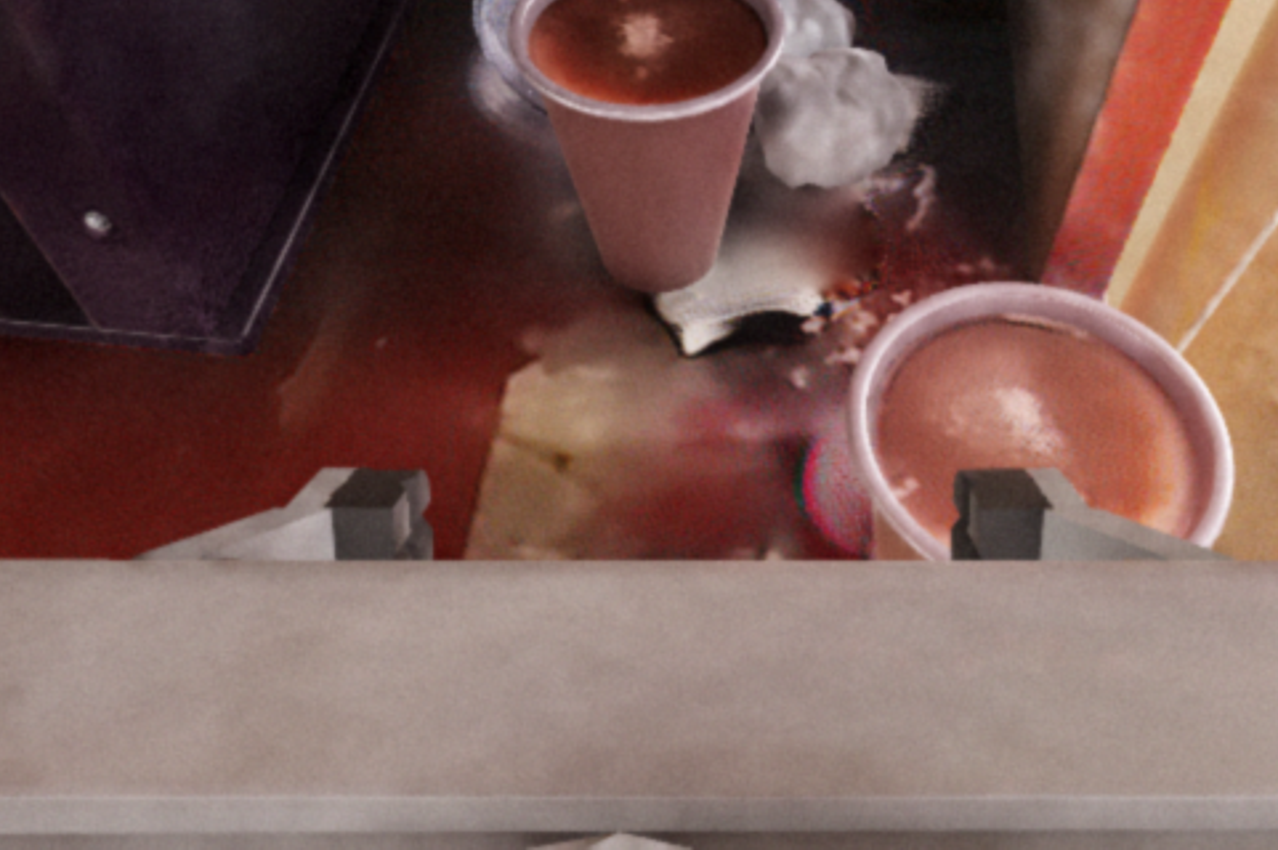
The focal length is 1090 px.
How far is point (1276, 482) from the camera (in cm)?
59.9
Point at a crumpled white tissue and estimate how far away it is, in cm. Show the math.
Pixel: (832, 94)
Opposite edges: (827, 50), (833, 185)
Apparent size = √((833 − 827)² + (185 − 50)²) = 135 px
Real size ≈ 6.1 cm
Distance = focal length × real size ÷ apparent size = 1090 × 6.1 ÷ 135 = 49.3 cm
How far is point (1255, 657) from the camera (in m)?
0.09
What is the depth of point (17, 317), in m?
0.42
